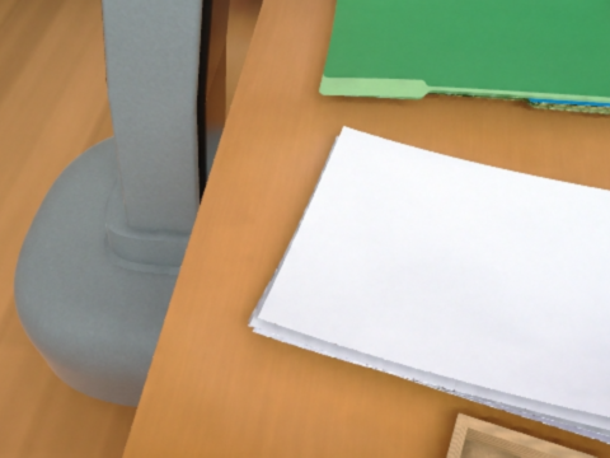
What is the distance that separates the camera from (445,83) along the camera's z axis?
70.0cm

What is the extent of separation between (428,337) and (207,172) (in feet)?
2.143

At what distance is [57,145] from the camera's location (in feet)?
6.046

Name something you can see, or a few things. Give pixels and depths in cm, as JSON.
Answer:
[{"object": "wooden tray", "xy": [538, 448], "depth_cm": 46.8}, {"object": "white paper sheet", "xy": [447, 281], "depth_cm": 56.8}]

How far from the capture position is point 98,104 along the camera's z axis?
1.944m

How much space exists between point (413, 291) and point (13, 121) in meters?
1.626

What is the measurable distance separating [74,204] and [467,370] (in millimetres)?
995

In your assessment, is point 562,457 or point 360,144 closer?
point 562,457

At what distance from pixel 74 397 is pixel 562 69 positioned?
1065 mm

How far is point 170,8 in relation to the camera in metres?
0.861

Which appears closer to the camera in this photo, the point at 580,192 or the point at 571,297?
the point at 571,297

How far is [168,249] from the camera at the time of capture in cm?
118.9

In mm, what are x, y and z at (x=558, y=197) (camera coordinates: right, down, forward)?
(212, -26, 612)

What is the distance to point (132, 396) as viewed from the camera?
1248mm

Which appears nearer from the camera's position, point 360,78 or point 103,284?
point 360,78

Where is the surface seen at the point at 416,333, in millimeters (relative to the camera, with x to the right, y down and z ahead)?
(81, 76, 531)

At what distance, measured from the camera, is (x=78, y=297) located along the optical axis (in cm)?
120.0

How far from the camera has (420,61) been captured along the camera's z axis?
73.2cm
